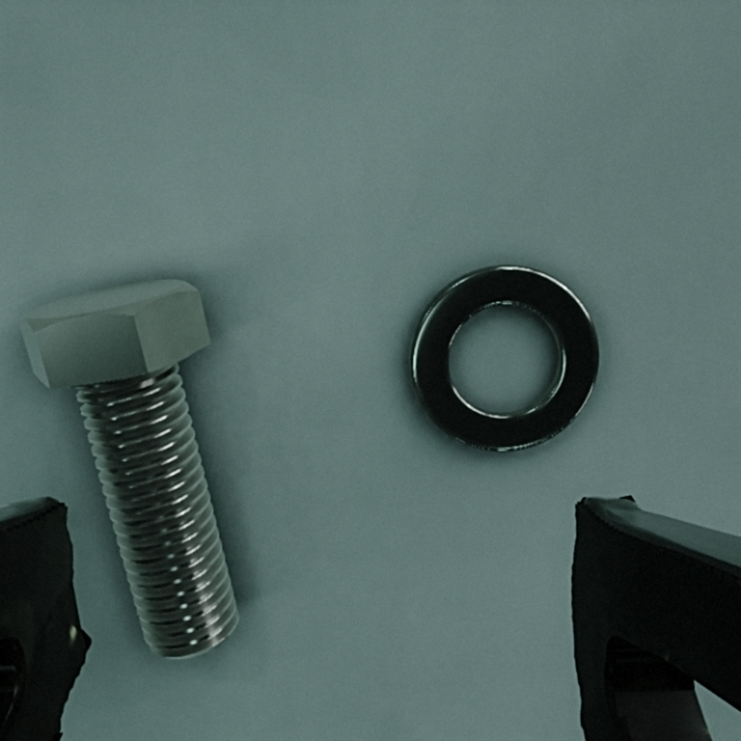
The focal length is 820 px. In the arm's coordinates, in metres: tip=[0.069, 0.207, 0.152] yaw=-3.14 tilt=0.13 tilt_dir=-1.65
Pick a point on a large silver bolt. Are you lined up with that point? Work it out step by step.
Large silver bolt: pixel (157, 326)
Where the gripper would land: (342, 384)
Gap right in the image ≈ -0.029 m
Gap up in the image ≈ 0.015 m
Image right, in the arm's axes = (cos(yaw), sin(yaw)) = (cos(-3.14), sin(-3.14)) = (-1.000, -0.002)
Image up, in the arm's axes = (-sin(yaw), cos(yaw)) = (0.002, -1.000)
Move = gap right · image right + gap up · image up = -0.029 · (-1.000, -0.002) + 0.015 · (0.002, -1.000) = (0.029, -0.015) m
Goal = tip + move = (0.069, 0.207) + (0.029, -0.015) = (0.098, 0.192) m
Distance to move = √(0.029² + (-0.015)²) = 0.033 m
Lined up (within 0.02 m)? 0.033 ≥ 0.02, so no
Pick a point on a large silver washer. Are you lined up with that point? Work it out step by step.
Large silver washer: pixel (512, 435)
Where the gripper would land: (342, 384)
Gap right in the image ≈ 0.033 m
Gap up in the image ≈ -0.009 m
Image right, in the arm's axes = (cos(yaw), sin(yaw)) = (cos(-3.14), sin(-3.14)) = (-1.000, -0.002)
Image up, in the arm's axes = (-sin(yaw), cos(yaw)) = (0.002, -1.000)
Move = gap right · image right + gap up · image up = 0.033 · (-1.000, -0.002) + (-0.009) · (0.002, -1.000) = (-0.033, 0.009) m
Goal = tip + move = (0.069, 0.207) + (-0.033, 0.009) = (0.036, 0.216) m
Distance to move = √((-0.033)² + 0.009²) = 0.034 m
Lined up (within 0.02 m)? 0.034 ≥ 0.02, so no
